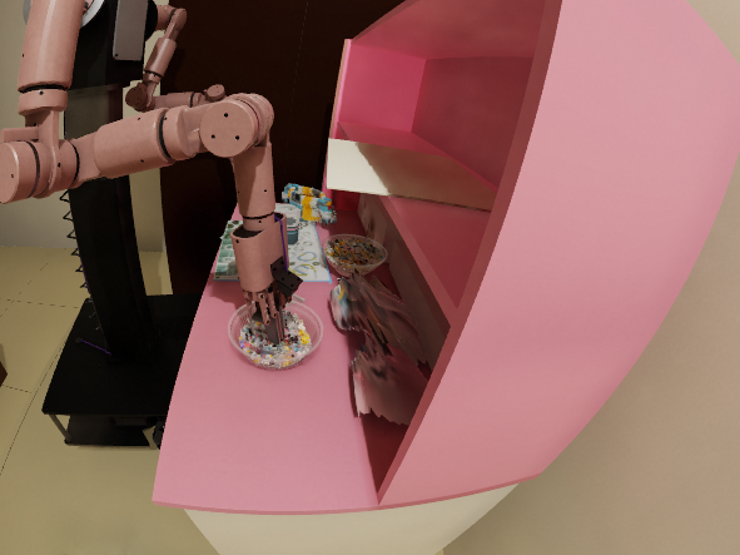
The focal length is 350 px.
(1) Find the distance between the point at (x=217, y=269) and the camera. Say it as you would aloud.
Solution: Seventy-four centimetres
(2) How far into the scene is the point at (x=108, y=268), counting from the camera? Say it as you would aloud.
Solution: Seventy-four centimetres
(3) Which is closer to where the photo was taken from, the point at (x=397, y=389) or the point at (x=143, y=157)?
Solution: The point at (x=143, y=157)
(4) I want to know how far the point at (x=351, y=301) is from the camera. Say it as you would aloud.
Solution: Sixty-four centimetres
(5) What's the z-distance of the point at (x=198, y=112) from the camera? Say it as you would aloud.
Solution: Thirty-one centimetres
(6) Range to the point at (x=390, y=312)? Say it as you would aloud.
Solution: Sixty-five centimetres
